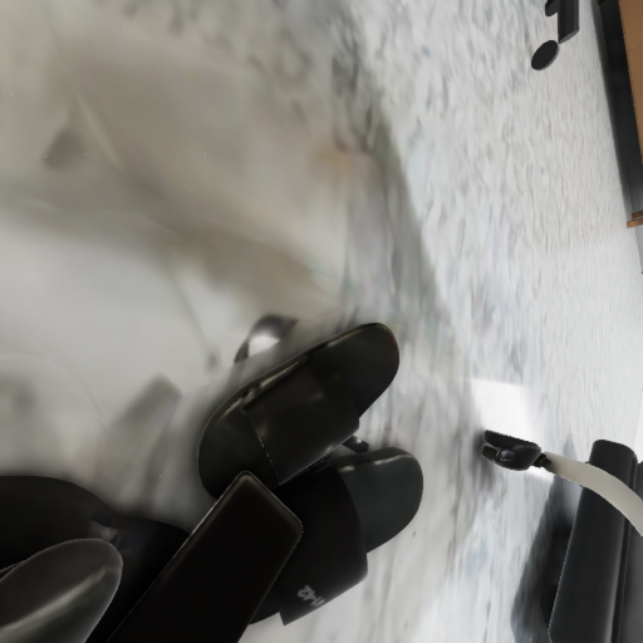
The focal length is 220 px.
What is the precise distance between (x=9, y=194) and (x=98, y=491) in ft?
0.66

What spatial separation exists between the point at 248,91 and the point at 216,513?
0.37 meters

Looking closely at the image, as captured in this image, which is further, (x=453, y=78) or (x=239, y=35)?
(x=453, y=78)

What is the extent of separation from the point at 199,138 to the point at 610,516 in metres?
0.94

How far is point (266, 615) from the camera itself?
0.19m

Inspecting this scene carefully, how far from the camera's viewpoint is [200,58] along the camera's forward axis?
0.20 metres

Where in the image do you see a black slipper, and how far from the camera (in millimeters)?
(328, 560), 178 millimeters

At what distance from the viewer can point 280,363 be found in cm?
21.8

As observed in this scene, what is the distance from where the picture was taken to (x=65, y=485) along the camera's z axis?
0.14 metres

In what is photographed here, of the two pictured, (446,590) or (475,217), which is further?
(475,217)

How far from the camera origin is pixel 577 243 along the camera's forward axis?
80.9 cm

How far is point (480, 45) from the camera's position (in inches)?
19.47

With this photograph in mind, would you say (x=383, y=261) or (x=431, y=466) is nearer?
(x=383, y=261)

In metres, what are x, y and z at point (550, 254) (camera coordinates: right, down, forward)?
(0.676, -0.198, 0.652)

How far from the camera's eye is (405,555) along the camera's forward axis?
287 millimetres

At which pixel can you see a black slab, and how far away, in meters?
(209, 610), 0.141 meters

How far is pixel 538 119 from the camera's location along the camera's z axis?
668mm

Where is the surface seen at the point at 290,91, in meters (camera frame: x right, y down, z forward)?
(-0.034, -0.253, 0.243)

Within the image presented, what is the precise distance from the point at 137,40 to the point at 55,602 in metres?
0.34
